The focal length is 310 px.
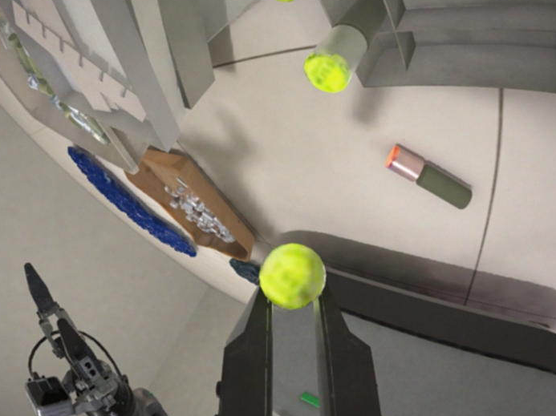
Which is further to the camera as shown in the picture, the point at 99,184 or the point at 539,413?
the point at 99,184

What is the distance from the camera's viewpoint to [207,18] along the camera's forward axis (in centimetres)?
20.5

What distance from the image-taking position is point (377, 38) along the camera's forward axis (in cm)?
15.8

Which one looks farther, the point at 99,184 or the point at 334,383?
the point at 99,184

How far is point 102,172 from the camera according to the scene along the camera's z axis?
0.865 meters

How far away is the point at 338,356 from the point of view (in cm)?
7.2

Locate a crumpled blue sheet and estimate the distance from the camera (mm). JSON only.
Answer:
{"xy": [132, 206], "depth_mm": 967}

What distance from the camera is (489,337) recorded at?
0.262m

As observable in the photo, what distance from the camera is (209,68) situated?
0.208 meters

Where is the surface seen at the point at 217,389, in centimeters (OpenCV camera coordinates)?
(-1.6, 4.9, 7.2)

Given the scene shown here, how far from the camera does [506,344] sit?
246 millimetres

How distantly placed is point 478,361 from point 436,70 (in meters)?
0.303

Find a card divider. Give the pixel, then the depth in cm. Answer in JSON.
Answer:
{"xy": [86, 67], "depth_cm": 16.8}

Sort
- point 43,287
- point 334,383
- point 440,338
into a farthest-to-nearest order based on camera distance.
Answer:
1. point 440,338
2. point 43,287
3. point 334,383

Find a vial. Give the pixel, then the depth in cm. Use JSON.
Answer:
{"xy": [297, 269], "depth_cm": 8.7}

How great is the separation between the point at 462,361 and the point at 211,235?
633 millimetres

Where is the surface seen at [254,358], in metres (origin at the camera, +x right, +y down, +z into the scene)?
(-0.006, 0.039, 0.072)

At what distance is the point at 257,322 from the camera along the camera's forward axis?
8.2 centimetres

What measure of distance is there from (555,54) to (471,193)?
13.8cm

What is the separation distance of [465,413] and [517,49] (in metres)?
0.330
